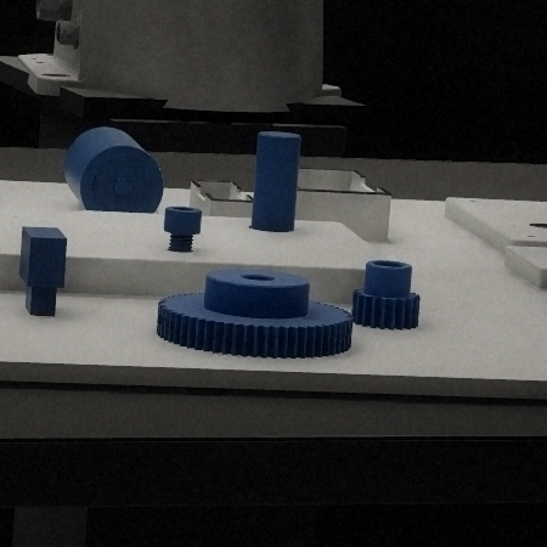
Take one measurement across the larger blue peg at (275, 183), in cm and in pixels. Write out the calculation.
Physical span ≈ 3.7 cm
Endpoints: (272, 231), (279, 132)
Apparent span = sqrt((279 - 272)^2 + (231 - 132)^2) = 99 px
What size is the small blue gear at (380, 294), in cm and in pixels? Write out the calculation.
Physical span ≈ 2.3 cm
Endpoints: (353, 292), (420, 297)
Apparent span = sqrt((420 - 353)^2 + (297 - 292)^2) = 67 px
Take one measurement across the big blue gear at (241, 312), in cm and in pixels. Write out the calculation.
Physical span ≈ 6.2 cm
Endpoints: (158, 307), (352, 319)
Apparent span = sqrt((352 - 158)^2 + (319 - 307)^2) = 194 px
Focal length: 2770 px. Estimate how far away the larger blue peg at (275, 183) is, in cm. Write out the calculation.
Distance from the camera = focal length * physical span / apparent span = 2770 * 3.7 / 99 = 103.5 cm
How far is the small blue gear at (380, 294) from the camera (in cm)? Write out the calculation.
Distance from the camera = focal length * physical span / apparent span = 2770 * 2.3 / 67 = 95.1 cm
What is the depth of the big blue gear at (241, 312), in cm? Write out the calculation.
Distance from the camera = focal length * physical span / apparent span = 2770 * 6.2 / 194 = 88.5 cm
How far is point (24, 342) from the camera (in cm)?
86.3
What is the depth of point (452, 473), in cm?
83.1
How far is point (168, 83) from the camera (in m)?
1.557
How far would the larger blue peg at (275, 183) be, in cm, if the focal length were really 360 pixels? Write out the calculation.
Distance from the camera = focal length * physical span / apparent span = 360 * 3.7 / 99 = 13.5 cm
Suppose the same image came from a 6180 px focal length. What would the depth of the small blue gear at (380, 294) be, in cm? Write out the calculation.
Distance from the camera = focal length * physical span / apparent span = 6180 * 2.3 / 67 = 212.1 cm
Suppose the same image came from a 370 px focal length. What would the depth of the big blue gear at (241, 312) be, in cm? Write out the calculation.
Distance from the camera = focal length * physical span / apparent span = 370 * 6.2 / 194 = 11.8 cm
